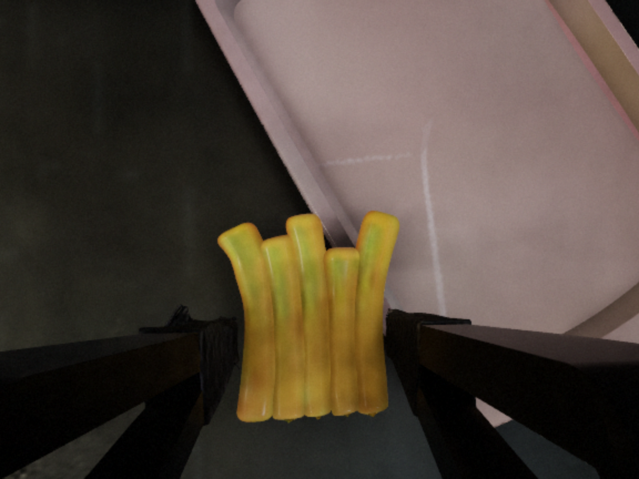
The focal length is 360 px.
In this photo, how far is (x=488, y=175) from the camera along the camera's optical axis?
0.147 meters

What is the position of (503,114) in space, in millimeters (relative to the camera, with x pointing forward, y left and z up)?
(150, -77, 53)

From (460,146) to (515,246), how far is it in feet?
0.152

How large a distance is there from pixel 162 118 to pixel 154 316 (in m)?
0.082

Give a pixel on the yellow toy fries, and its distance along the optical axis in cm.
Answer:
(312, 309), 10.4 cm

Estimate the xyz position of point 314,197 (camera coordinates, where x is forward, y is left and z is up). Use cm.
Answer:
(13.5, 0.2, 1.6)

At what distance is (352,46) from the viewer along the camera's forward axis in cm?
15.2

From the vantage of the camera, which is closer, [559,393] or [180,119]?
[559,393]

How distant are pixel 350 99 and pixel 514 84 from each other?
0.233 ft

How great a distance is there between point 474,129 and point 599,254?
0.235ft

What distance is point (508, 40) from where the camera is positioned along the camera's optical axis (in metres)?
0.154

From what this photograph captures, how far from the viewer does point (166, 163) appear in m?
0.149

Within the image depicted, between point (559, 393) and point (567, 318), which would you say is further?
point (567, 318)

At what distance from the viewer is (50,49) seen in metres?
0.153

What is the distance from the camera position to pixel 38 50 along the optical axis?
0.153 meters

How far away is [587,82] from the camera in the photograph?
0.153 meters

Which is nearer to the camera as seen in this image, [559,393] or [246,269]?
[559,393]

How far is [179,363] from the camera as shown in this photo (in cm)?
7.5
